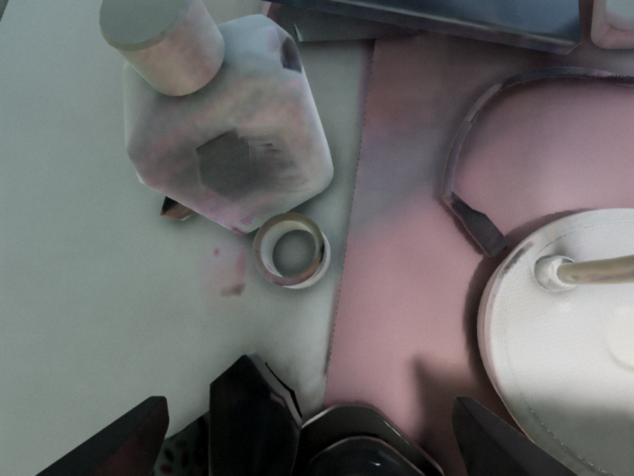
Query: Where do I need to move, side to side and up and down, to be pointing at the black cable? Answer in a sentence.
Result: 75 mm right and 40 mm up should do it.
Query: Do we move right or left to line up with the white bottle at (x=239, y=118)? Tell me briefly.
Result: My answer: left.
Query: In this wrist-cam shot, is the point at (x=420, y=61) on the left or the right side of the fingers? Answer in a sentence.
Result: For the point at (x=420, y=61), it's right.
